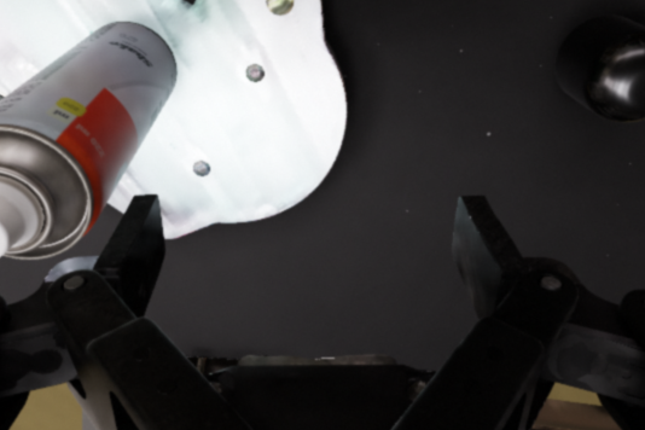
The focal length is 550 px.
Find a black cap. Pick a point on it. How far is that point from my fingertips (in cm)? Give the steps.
Where the fingertips would meet: at (310, 200), depth ≈ 17.5 cm
Black cap: at (626, 60), depth ≈ 28.3 cm
Ahead = object depth − fingertip depth = 28.3 − 17.5 = 10.8 cm
Right of the fingertips ≈ 16.3 cm
Down from the fingertips ≈ -6.1 cm
Straight-line distance = √(ahead² + right² + down²) = √(10.8² + 16.3² + (-6.1)²) = 20.5 cm
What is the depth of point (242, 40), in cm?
30.4
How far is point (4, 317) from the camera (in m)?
0.111
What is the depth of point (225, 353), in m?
0.430
